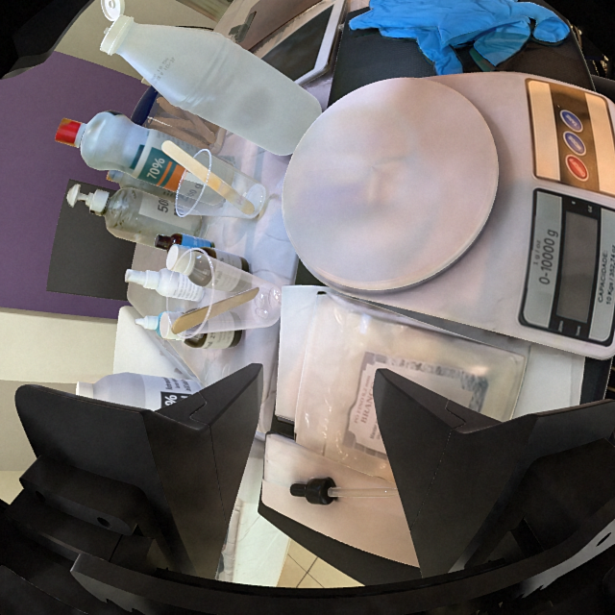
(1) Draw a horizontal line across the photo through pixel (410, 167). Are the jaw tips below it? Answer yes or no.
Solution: Yes.
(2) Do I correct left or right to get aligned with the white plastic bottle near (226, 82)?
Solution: Left.
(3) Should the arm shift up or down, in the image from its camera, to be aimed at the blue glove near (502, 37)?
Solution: Up.
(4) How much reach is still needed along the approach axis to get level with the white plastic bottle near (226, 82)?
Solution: 144 mm.
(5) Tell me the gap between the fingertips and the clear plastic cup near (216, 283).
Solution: 135 mm.
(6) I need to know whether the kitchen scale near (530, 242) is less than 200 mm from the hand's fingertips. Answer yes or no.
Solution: Yes.
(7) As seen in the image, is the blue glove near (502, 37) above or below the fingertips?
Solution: Above.
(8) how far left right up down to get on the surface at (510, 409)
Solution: Right by 107 mm, down by 36 mm.
